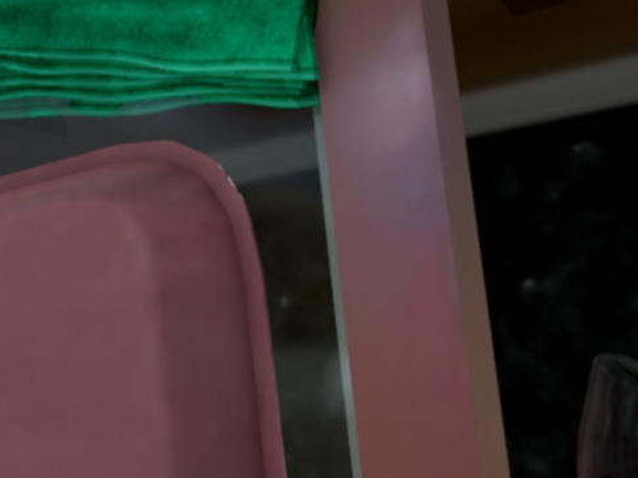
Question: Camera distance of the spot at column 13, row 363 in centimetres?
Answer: 31.9

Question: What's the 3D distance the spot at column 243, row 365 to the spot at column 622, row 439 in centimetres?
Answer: 24.5

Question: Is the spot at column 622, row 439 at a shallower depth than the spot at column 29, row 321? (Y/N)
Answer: Y

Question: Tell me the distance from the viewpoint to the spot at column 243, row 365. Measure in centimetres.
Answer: 30.7

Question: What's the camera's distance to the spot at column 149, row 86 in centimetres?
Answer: 34.3

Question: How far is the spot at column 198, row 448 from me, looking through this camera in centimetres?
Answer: 29.1

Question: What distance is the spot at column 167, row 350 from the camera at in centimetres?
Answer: 29.0

